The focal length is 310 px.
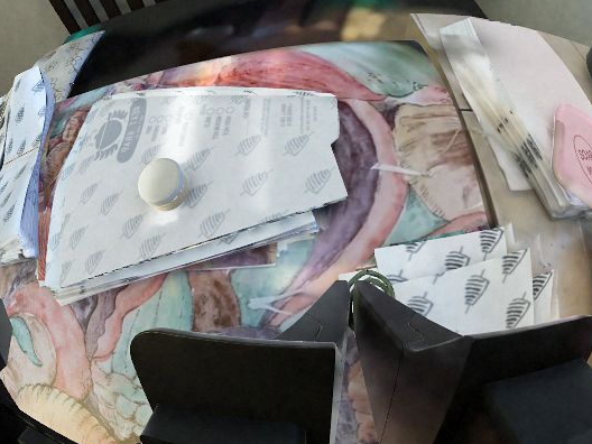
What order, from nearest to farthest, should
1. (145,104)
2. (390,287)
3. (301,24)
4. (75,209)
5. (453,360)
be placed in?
(453,360) < (390,287) < (75,209) < (145,104) < (301,24)

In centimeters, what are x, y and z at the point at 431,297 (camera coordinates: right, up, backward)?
(9.0, -5.2, -18.7)

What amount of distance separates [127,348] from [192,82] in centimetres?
27.9

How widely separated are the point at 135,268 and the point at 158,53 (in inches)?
38.97

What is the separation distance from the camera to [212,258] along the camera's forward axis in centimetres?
22.9

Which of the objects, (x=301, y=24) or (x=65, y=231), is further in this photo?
(x=301, y=24)

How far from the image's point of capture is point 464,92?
0.261 m

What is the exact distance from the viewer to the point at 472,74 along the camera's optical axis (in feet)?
0.832

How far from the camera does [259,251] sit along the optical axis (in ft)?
0.764

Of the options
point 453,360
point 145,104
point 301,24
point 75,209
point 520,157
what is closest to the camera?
point 453,360

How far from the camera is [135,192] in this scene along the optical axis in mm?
243

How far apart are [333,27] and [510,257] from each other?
96.0 cm

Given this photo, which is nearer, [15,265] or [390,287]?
[390,287]

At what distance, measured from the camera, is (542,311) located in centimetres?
16.7

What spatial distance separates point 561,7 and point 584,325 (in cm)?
113.7

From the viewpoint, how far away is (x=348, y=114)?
27.0 cm

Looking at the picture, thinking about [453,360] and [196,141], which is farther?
[196,141]

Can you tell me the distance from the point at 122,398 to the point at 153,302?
0.092 m

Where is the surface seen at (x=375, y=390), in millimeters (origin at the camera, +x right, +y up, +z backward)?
(20, -46, -72)

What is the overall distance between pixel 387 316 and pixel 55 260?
11.93 inches

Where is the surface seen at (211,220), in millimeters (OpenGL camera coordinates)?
(-65, 1, -228)

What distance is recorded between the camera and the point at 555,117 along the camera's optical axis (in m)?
0.201

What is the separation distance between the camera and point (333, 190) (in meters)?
0.228
